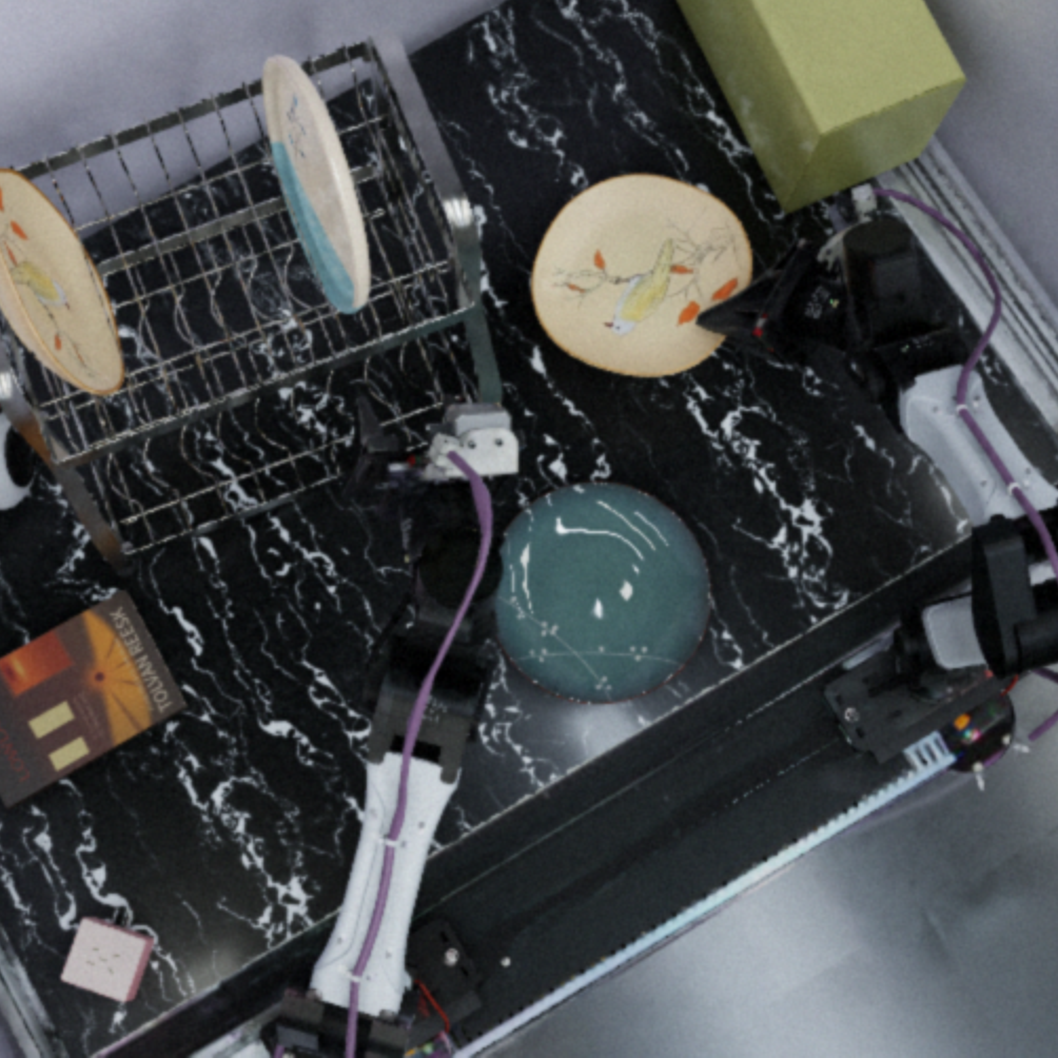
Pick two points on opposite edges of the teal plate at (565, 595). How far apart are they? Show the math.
Physical size ≈ 21.2 cm
Opposite edges: (603, 480), (603, 703)
Size in pixels = 703 - 480 = 223 px
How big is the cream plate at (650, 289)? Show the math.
Physical size ≈ 19.7 cm
Opposite edges: (598, 368), (681, 181)
Size in pixels = √((681 - 598)² + (368 - 181)²) = 205 px
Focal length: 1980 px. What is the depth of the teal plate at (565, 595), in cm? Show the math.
Depth = focal length · physical size / size in pixels = 1980 · 21.2 / 223 = 188.2 cm
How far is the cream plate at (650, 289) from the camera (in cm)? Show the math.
Depth = focal length · physical size / size in pixels = 1980 · 19.7 / 205 = 190.3 cm
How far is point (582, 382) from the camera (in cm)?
194.9
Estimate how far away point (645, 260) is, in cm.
185.9
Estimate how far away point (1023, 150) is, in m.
1.90
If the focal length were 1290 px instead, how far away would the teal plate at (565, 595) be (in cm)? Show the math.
Depth = focal length · physical size / size in pixels = 1290 · 21.2 / 223 = 122.6 cm
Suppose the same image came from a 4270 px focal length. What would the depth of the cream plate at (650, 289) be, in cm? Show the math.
Depth = focal length · physical size / size in pixels = 4270 · 19.7 / 205 = 410.3 cm
